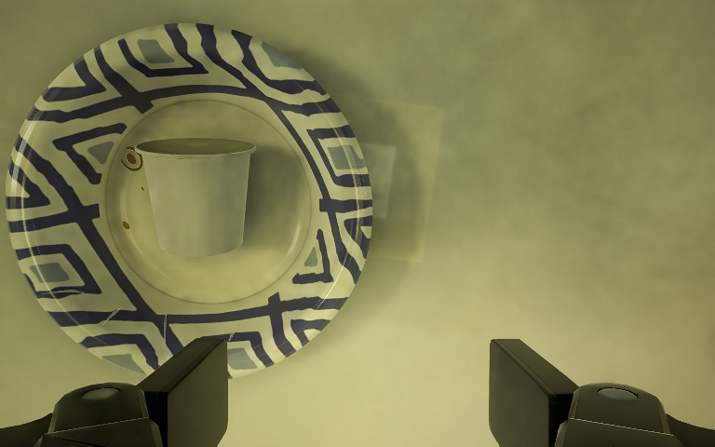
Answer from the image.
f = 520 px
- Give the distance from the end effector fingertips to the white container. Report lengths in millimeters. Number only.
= 115
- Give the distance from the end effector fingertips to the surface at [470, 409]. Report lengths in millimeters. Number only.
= 177
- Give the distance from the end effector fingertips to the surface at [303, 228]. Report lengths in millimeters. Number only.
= 137
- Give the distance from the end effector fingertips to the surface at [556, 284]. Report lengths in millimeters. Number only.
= 181
